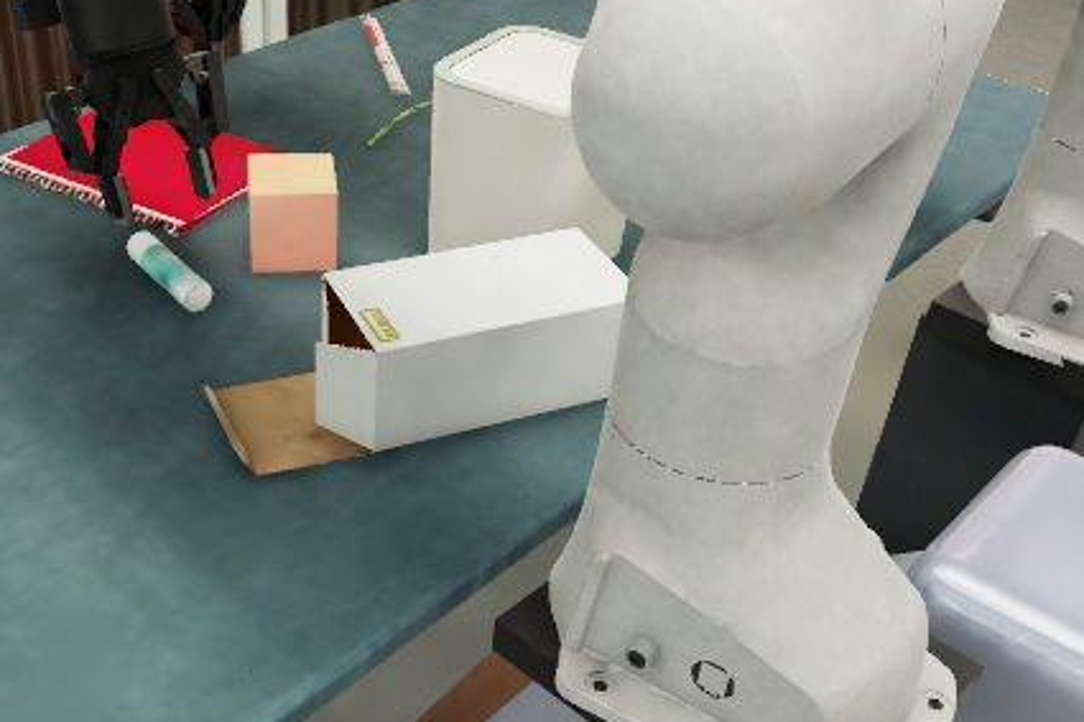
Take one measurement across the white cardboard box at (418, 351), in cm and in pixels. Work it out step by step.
Actual size ≈ 12.6 cm
Edges: (397, 260), (439, 435)
Size in pixels = √((439 − 397)² + (435 − 260)²) = 180 px
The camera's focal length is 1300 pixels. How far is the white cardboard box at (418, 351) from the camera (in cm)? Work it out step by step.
Distance = focal length × actual size ÷ size in pixels = 1300 × 12.6 ÷ 180 = 91.0 cm
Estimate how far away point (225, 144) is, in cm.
119.9
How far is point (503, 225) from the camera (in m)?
0.992
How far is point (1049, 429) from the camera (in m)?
0.990
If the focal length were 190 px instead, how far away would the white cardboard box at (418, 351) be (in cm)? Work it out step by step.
Distance = focal length × actual size ÷ size in pixels = 190 × 12.6 ÷ 180 = 13.3 cm
